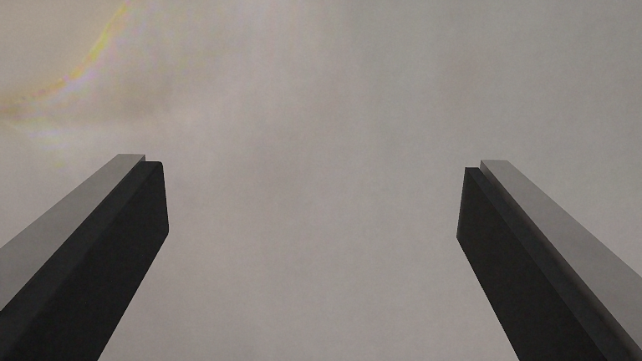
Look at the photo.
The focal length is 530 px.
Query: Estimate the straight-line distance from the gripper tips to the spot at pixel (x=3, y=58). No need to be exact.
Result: 22 centimeters
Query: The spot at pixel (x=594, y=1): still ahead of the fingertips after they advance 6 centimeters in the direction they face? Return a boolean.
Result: True
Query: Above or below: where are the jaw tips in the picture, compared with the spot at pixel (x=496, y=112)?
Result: Below
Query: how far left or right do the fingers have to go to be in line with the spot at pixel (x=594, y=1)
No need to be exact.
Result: Right by 11 centimeters
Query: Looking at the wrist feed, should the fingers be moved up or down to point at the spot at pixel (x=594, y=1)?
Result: Up
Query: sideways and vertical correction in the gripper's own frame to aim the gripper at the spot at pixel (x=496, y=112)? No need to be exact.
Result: Right by 8 centimeters; down by 2 centimeters
